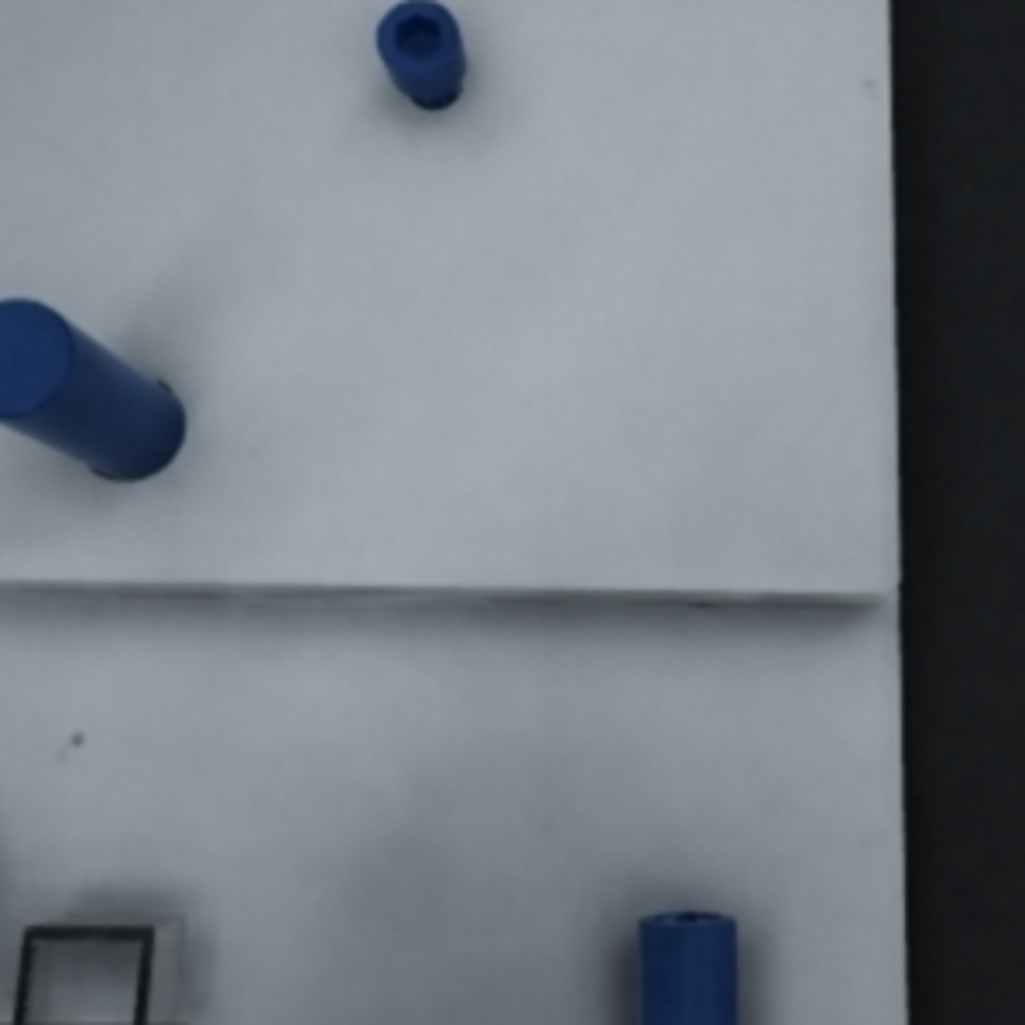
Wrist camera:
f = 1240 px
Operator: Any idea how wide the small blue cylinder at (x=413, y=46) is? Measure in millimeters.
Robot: ~13 mm.
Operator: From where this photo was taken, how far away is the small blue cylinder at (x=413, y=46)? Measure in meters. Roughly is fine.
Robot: ~0.19 m.
